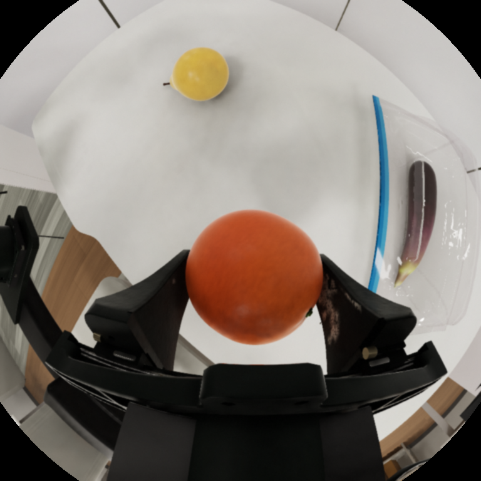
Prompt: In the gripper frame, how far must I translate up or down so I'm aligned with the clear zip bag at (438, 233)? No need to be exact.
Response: 1 cm up

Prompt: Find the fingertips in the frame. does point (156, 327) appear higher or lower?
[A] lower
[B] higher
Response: [A]

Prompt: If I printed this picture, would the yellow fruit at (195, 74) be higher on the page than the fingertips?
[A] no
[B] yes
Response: [B]

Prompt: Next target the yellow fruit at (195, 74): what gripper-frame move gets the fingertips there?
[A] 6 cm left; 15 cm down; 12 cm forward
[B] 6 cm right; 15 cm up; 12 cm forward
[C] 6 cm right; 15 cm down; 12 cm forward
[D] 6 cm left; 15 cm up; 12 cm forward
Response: [D]

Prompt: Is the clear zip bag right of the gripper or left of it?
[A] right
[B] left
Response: [A]

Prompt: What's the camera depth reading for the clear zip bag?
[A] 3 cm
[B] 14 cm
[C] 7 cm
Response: [B]

